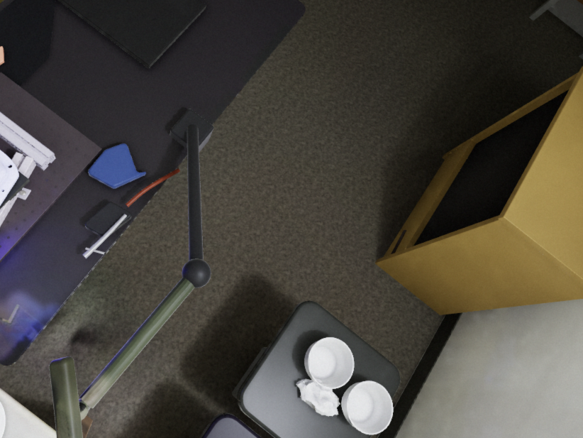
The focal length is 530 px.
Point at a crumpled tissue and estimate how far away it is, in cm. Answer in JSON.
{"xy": [321, 403], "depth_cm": 144.2}
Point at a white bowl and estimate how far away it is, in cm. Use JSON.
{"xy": [323, 359], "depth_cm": 152.3}
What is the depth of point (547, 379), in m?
1.399
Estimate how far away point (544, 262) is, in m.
1.445
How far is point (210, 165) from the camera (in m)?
2.106
